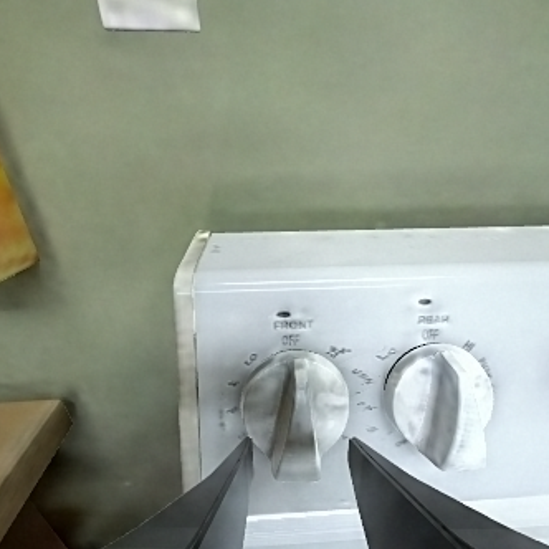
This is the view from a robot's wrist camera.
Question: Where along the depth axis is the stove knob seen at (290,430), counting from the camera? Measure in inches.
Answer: Approximately 4.8in.

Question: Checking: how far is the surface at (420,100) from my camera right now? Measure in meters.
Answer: Approximately 0.189m.

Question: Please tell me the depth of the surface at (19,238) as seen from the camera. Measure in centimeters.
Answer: It's about 24.2cm away.

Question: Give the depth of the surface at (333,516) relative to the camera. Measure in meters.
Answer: Maybe 0.263m.

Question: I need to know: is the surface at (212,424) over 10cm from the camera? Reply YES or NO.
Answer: YES

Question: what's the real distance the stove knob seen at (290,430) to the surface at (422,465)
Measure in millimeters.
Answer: I get 90mm.

